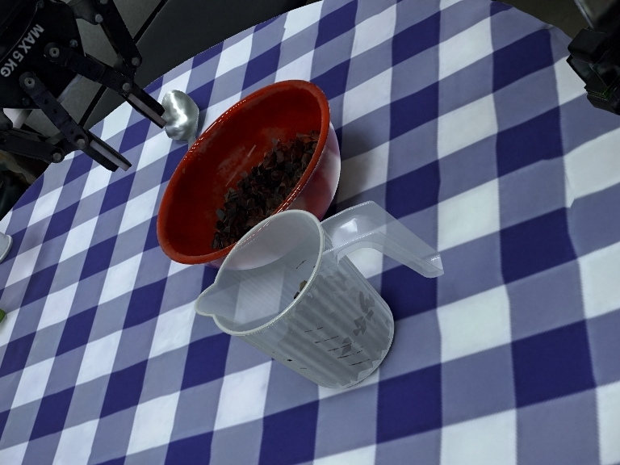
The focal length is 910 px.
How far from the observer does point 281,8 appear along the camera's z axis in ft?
5.135

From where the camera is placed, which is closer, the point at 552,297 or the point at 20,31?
the point at 552,297

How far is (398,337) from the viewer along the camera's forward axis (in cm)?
54.6

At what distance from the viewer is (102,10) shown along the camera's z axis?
60.9cm

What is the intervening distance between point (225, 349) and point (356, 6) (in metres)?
0.343

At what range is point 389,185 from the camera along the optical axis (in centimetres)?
63.4

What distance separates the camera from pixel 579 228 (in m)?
0.505

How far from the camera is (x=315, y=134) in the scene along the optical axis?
2.192 ft

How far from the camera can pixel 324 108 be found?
0.633 meters

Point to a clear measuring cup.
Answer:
[335,302]

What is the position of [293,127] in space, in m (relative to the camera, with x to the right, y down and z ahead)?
(-0.013, -0.082, 0.713)

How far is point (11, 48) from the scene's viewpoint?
0.569m

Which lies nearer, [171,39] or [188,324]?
[188,324]

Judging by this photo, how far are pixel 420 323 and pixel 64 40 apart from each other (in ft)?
0.982

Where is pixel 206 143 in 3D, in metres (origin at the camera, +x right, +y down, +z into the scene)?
(-0.083, -0.071, 0.726)

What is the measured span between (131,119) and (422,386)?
573 millimetres

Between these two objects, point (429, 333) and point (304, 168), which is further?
point (304, 168)

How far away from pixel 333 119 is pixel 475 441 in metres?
0.333
